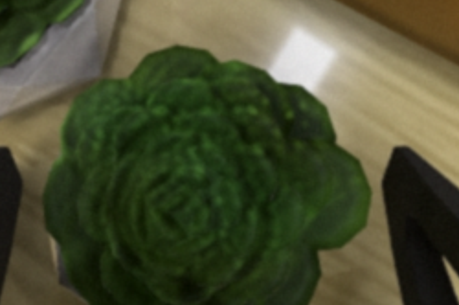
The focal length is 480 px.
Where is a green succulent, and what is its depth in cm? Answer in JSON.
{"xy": [206, 195], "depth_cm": 9.6}
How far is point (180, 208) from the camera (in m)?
0.10
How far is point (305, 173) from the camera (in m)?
0.10
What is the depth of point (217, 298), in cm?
10.2
